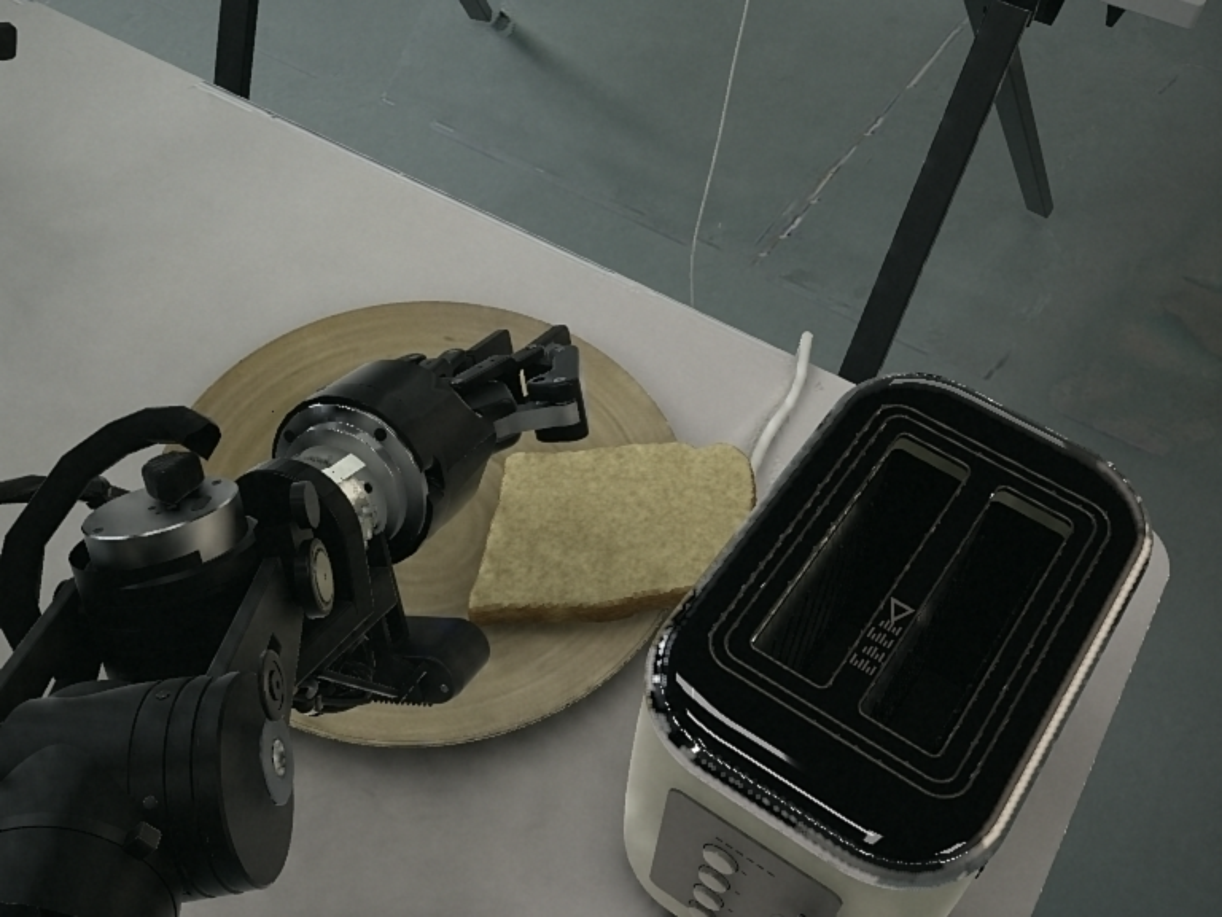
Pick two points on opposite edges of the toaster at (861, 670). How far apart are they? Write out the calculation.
True size ≈ 15.3 cm
Edges: (695, 582), (1043, 766)
Size in the image = √((1043 - 695)² + (766 - 582)²) = 394 px
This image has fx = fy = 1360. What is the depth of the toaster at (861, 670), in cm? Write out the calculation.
Depth = focal length · true size / size in the image = 1360 · 15.3 / 394 = 52.8 cm
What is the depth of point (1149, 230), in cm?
207.7
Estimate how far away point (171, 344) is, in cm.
85.4
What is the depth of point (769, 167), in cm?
211.3
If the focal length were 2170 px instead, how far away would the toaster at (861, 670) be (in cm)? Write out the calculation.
Depth = focal length · true size / size in the image = 2170 · 15.3 / 394 = 84.3 cm
